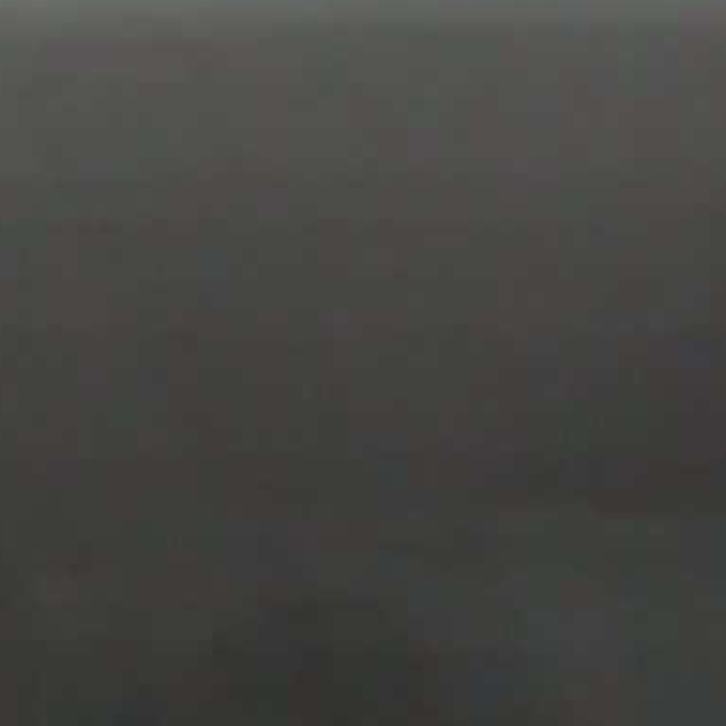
3D distance between pixel (433, 721) and pixel (89, 34) ... 0.018 m
d(pixel (661, 113), pixel (236, 21)) ... 0.011 m
distance from camera to pixel (661, 113) ... 0.023 m
pixel (484, 463) camera depth ... 0.020 m
pixel (550, 399) depth ... 0.021 m
camera-to-pixel (661, 465) distance ... 0.020 m
depth to pixel (89, 34) ... 0.024 m
distance pixel (484, 463) to pixel (550, 399) ... 0.002 m
